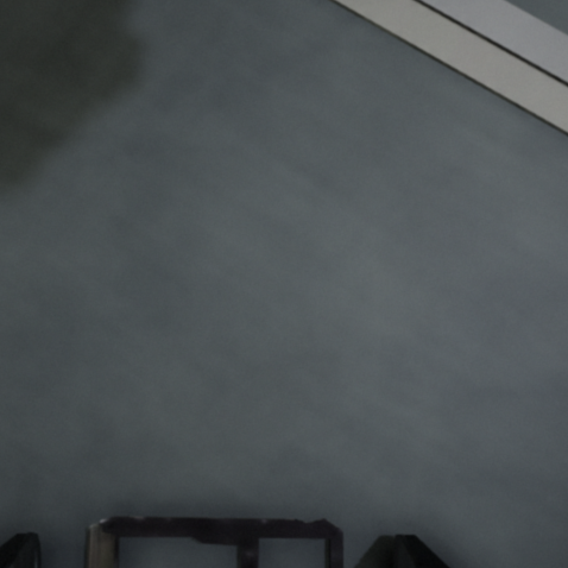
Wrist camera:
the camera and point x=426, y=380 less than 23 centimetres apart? yes
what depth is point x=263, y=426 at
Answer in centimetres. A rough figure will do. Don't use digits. eleven centimetres
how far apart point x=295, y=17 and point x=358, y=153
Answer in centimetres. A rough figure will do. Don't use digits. two centimetres
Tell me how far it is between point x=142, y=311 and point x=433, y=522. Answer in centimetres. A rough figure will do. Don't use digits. five centimetres
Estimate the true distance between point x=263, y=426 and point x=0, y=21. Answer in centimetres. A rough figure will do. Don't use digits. seven centimetres
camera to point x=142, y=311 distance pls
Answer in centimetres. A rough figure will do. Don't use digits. eleven centimetres
